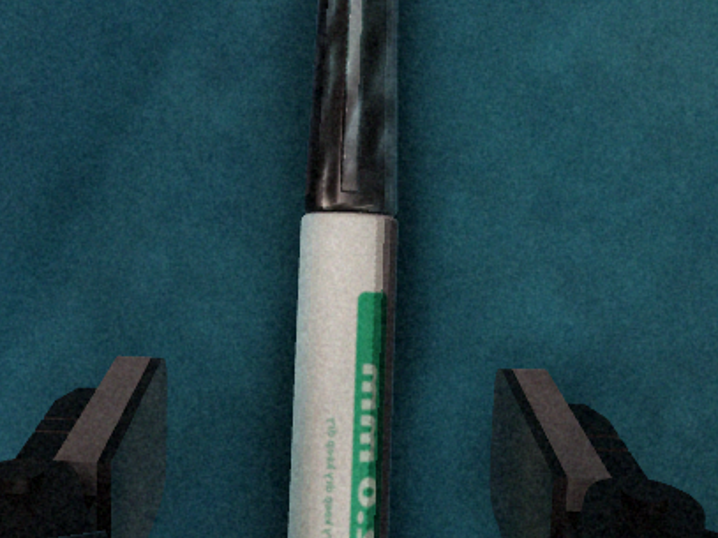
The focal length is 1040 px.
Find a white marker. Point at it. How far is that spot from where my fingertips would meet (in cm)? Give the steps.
Where the fingertips would meet: at (328, 435), depth ≈ 15.1 cm
White marker: at (332, 350), depth ≈ 16.3 cm
Forward = object depth - fingertip depth = 16.3 - 15.1 = 1.2 cm
Right of the fingertips ≈ 0.1 cm
Down from the fingertips ≈ -1.0 cm
Total distance = √(forward² + right² + down²) = √(1.2² + 0.1² + (-1.0)²) = 1.6 cm
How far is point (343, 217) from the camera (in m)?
0.17
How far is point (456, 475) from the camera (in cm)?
17.5
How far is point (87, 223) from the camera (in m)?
0.18
